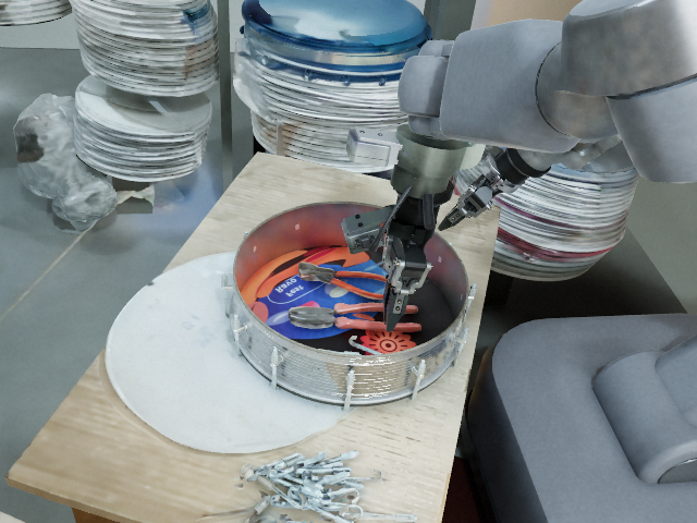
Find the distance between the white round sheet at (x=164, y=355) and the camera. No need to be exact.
93cm

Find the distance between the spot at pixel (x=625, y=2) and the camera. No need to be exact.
38cm

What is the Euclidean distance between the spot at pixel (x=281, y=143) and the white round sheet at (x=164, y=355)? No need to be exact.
58cm

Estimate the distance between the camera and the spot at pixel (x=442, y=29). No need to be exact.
126cm

